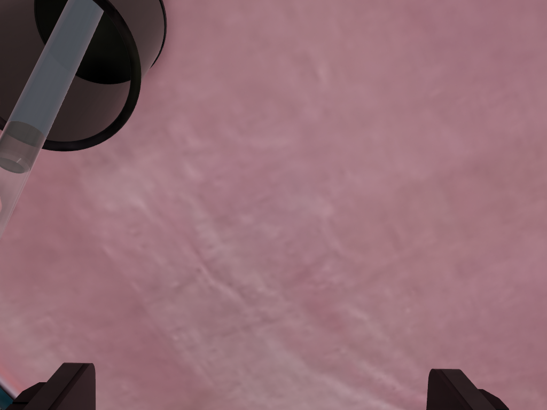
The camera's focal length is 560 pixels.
Homework: in the wrist camera image, how far above or below the gripper axis is the spot at (130, 97)? (Unit: millimetres) Use signs: + is up.
Answer:
+87
Looking down the gripper's axis, how far ahead of the tips is the spot at (130, 97)? (Unit: millimetres)
Answer:
143
need to line up on the spot at (97, 41), how much each way
(Unit: millimetres) Count left and up as positive.
Answer:
+104, +130
Gripper needs to go left or right to reach the spot at (162, 2)?
Answer:
left
From the fingertips, how far forward (along the gripper axis) is the spot at (162, 2)? (Unit: millimetres)
Answer:
222
